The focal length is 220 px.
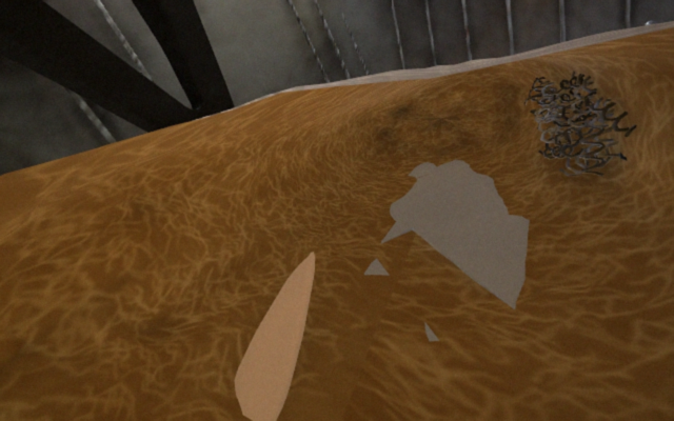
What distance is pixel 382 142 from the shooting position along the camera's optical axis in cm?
12.0

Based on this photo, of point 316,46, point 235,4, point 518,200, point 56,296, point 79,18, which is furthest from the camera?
point 316,46

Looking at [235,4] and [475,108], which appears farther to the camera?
[235,4]

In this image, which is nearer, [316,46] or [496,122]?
[496,122]

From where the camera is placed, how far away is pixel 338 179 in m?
0.098

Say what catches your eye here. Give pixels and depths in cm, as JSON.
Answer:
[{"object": "gray steel wool scrubber", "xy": [549, 114], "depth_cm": 6.3}, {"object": "wire drainer basket", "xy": [135, 58], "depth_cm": 8.8}]

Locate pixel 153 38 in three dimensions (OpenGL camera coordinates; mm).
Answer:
(-82, 77, -99)

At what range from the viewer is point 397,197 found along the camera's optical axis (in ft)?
0.278

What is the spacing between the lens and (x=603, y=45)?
26 mm

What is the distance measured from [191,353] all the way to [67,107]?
0.341 feet

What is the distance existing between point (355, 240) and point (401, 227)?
1.5 centimetres

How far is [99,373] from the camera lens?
35 millimetres

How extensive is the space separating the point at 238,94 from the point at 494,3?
0.600 ft

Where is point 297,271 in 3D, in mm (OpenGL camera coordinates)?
(-11, -17, -60)

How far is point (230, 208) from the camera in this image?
6.2cm

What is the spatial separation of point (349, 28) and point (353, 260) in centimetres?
20.8

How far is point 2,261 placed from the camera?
2.5 cm

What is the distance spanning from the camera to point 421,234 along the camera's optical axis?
0.204ft
